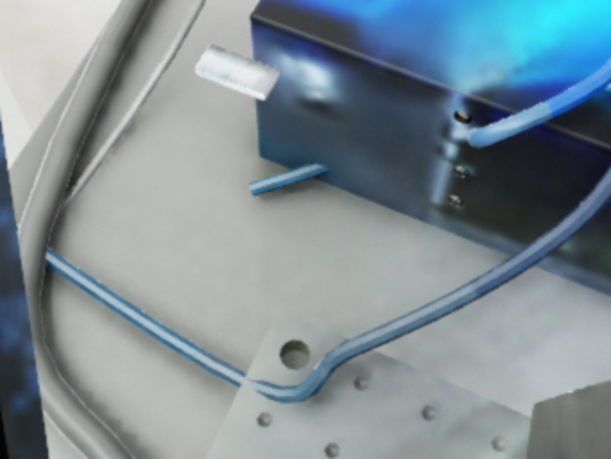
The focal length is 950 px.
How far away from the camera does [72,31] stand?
1312 mm

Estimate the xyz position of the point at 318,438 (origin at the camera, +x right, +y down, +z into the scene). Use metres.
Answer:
(0.004, 0.071, 0.325)

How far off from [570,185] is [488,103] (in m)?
0.043

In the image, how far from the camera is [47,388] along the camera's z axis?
325 mm

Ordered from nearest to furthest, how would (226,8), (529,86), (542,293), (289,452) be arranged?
(529,86) < (289,452) < (542,293) < (226,8)

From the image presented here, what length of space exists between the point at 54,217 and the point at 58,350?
0.052m

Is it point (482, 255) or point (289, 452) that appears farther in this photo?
point (482, 255)

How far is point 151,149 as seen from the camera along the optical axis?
15.19 inches

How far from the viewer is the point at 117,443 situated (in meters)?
0.315

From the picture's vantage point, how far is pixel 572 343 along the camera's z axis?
354 mm

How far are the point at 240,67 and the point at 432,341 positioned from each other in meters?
0.131

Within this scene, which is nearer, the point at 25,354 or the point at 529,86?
the point at 25,354

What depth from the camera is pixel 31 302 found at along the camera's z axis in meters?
0.345

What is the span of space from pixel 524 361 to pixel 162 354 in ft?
0.437

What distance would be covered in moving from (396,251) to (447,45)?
0.323ft

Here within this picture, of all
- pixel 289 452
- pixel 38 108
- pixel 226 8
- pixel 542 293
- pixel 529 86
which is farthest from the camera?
pixel 38 108

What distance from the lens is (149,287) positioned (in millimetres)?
361

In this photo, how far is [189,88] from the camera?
0.399 meters

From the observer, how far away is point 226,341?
1.155ft

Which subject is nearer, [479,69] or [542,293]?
[479,69]

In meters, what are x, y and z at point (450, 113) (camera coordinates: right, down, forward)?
(0.046, -0.037, 0.299)

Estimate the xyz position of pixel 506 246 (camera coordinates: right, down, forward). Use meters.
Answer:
(0.076, 0.006, 0.360)
